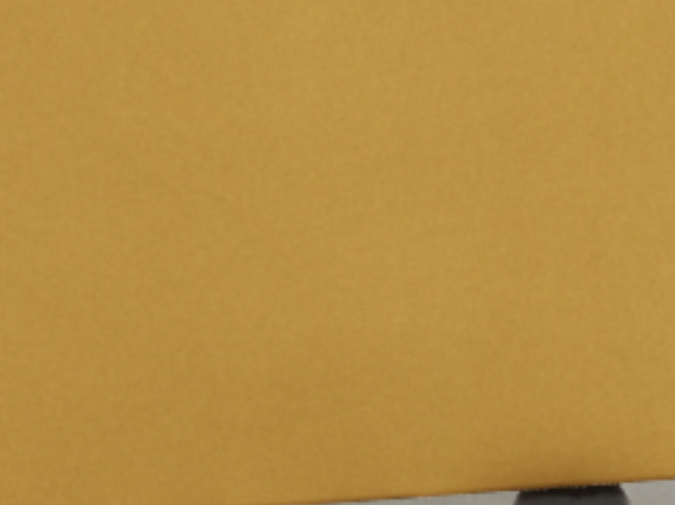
the depth at the surface at x=259, y=198? Reply in plain English.

Somewhere near 0.096 m.

How far away from the viewer does the surface at x=243, y=248 sit? Reply in plain English.

Roughly 0.097 m.

Tell me the distance between the surface at x=434, y=312 and the surface at x=579, y=431. Reply in plain English.

approx 0.016 m

